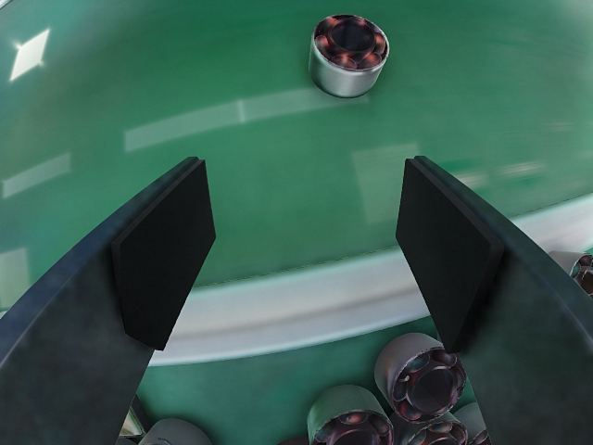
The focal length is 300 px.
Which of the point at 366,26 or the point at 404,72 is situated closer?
the point at 366,26

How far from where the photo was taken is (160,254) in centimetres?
6.1

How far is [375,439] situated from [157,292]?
0.14 meters

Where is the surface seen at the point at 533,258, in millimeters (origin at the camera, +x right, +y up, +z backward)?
(37, -6, -37)

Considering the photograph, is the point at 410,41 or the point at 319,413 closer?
the point at 319,413

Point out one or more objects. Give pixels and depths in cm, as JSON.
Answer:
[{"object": "stator", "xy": [393, 362], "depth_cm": 14.0}]

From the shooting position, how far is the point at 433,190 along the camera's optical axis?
67 mm

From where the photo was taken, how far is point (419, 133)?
17.6 cm

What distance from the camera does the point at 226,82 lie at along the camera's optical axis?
0.581 ft

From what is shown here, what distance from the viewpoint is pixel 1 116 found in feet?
0.57

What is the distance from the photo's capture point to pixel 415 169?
0.08m

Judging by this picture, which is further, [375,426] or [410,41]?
[410,41]

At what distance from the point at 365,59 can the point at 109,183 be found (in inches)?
6.80

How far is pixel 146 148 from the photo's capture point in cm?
17.1

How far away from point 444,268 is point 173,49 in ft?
0.71

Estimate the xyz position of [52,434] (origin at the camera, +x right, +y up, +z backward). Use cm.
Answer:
(-3.3, -2.9, -2.4)

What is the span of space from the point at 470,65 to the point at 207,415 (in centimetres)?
30.9

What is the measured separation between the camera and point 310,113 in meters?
0.18
